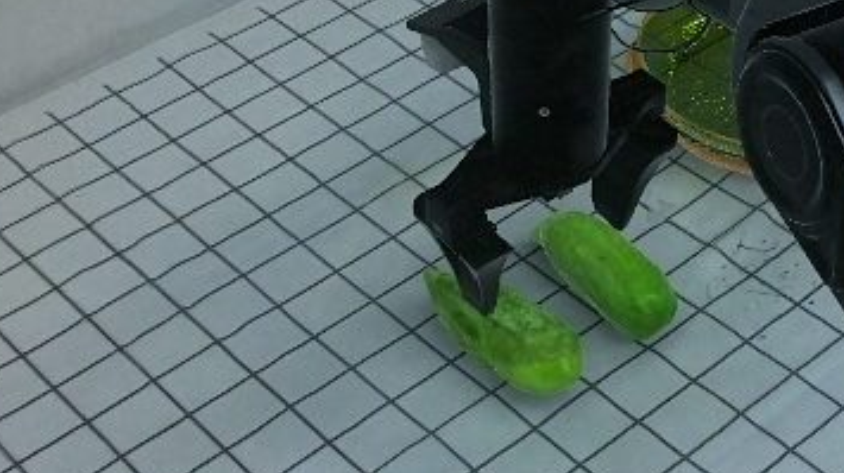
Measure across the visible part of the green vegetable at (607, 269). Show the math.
Real size ≈ 4.6 cm
Opposite edges: (582, 297), (632, 243)
Size in the image = √((632 - 582)² + (297 - 243)²) = 74 px
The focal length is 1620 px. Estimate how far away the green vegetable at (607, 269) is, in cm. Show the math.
Depth = focal length · real size / size in the image = 1620 · 4.6 / 74 = 100.7 cm
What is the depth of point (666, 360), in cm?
100.4
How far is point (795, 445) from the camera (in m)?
0.954
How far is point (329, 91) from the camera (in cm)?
121.3
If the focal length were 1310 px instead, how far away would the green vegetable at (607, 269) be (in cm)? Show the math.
Depth = focal length · real size / size in the image = 1310 · 4.6 / 74 = 81.4 cm
